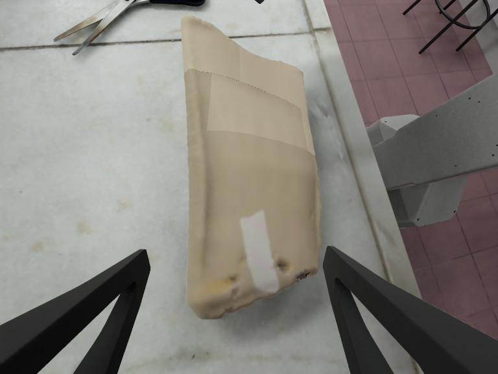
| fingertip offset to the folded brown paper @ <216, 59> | 1.7 centimeters left, then 9.1 centimeters up, then 11.4 centimeters forward |
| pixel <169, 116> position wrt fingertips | 7.9 centimeters left, then 3.8 centimeters up, then 17.2 centimeters forward |
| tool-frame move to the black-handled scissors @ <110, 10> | 15.0 centimeters left, then 14.5 centimeters up, then 24.0 centimeters forward |
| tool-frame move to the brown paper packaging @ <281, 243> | 3.1 centimeters right, then 3.1 centimeters down, then 4.3 centimeters forward |
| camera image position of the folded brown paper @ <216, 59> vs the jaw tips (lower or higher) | higher |
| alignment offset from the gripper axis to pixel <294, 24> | 7.2 centimeters right, then 13.9 centimeters up |
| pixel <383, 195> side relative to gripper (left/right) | right |
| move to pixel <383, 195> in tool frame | 16.6 centimeters right, then 4.6 centimeters down, then 14.1 centimeters forward |
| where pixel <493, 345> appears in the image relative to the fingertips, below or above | below |
